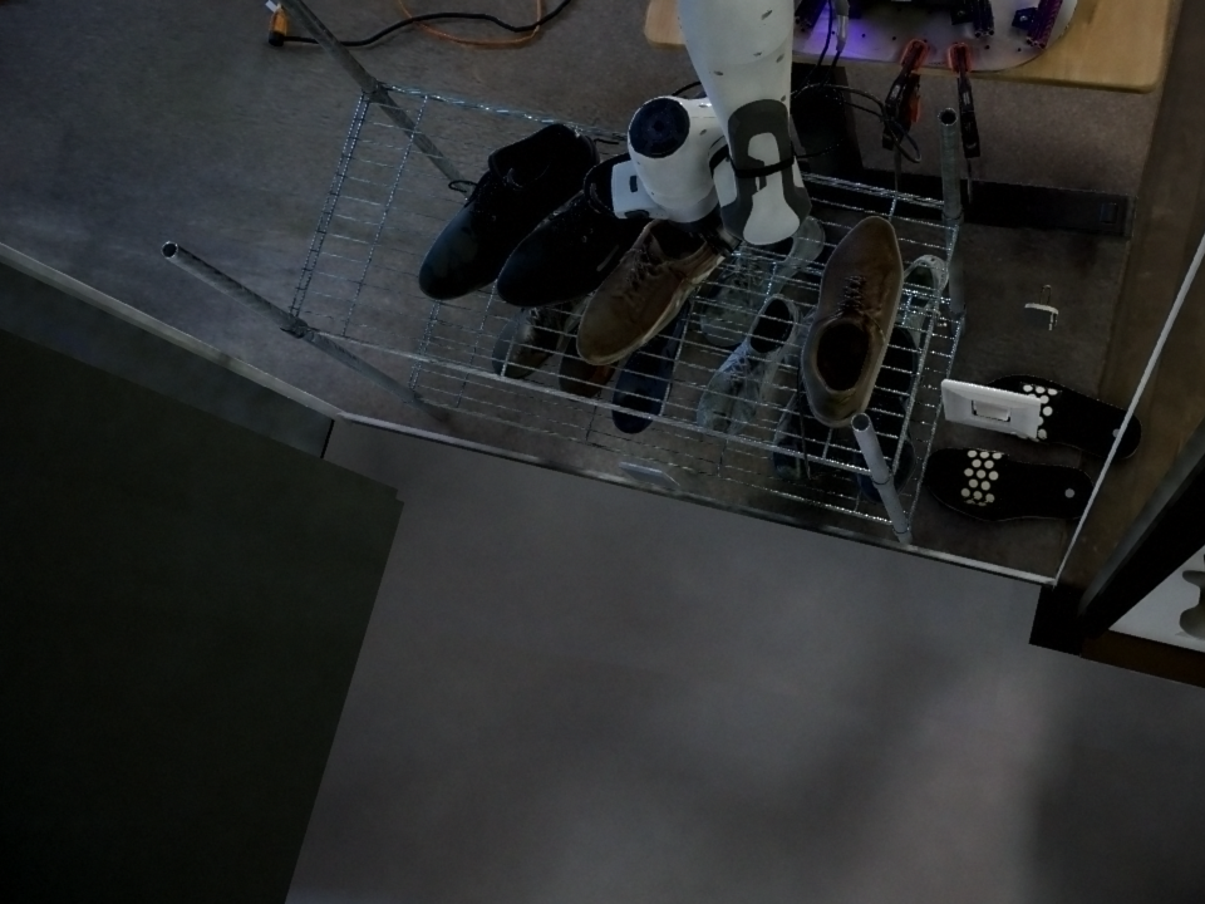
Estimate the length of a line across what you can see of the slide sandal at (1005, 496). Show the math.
Physical size ~ 10.7 cm
Opposite edges: (1002, 520), (1012, 459)
Size in pixels = sqrt((1012 - 1002)**2 + (520 - 459)**2) = 62 px
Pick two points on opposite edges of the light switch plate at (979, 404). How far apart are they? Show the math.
Physical size ~ 8.1 cm
Opposite edges: (942, 399), (1039, 418)
Size in pixels = sqrt((1039 - 942)**2 + (418 - 399)**2) = 99 px
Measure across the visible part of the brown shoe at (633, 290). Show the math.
Physical size ~ 10.3 cm
Opposite edges: (610, 273), (670, 319)
Size in pixels = sqrt((670 - 610)**2 + (319 - 273)**2) = 76 px
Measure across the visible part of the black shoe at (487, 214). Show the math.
Physical size ~ 30.7 cm
Opposite edges: (419, 287), (570, 128)
Size in pixels = sqrt((570 - 419)**2 + (287 - 128)**2) = 219 px
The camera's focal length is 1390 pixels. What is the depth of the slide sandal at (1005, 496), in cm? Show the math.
Distance = focal length * physical size / size in pixels = 1390 * 10.7 / 62 = 239.9 cm
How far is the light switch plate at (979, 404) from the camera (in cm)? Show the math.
Distance = focal length * physical size / size in pixels = 1390 * 8.1 / 99 = 113.7 cm
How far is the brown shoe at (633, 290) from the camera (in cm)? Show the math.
Distance = focal length * physical size / size in pixels = 1390 * 10.3 / 76 = 188.4 cm
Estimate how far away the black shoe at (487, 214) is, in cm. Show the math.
Distance = focal length * physical size / size in pixels = 1390 * 30.7 / 219 = 194.9 cm
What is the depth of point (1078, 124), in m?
2.502
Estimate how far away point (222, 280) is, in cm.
182.6
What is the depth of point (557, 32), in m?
2.702
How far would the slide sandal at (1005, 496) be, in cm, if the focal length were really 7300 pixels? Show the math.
Distance = focal length * physical size / size in pixels = 7300 * 10.7 / 62 = 1259.8 cm
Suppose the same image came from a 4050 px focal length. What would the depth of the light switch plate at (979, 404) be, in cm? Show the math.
Distance = focal length * physical size / size in pixels = 4050 * 8.1 / 99 = 331.4 cm
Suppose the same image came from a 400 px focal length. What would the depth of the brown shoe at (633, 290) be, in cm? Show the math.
Distance = focal length * physical size / size in pixels = 400 * 10.3 / 76 = 54.2 cm
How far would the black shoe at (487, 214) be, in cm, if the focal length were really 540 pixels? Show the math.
Distance = focal length * physical size / size in pixels = 540 * 30.7 / 219 = 75.7 cm
